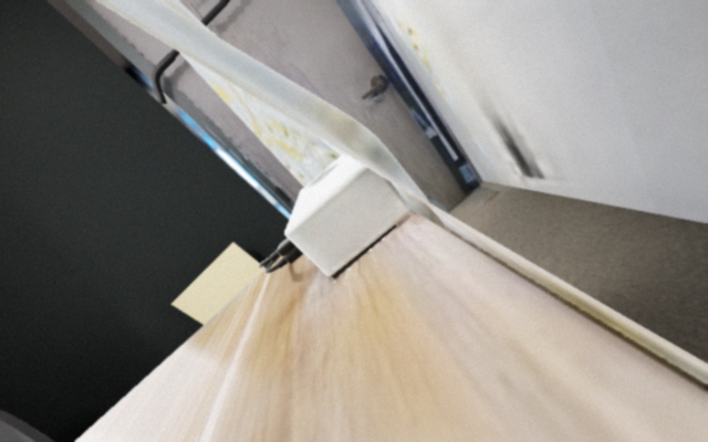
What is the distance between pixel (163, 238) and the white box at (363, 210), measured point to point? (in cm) 170.4
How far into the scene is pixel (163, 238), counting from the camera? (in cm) 139.3
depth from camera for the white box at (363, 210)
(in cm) 14.3
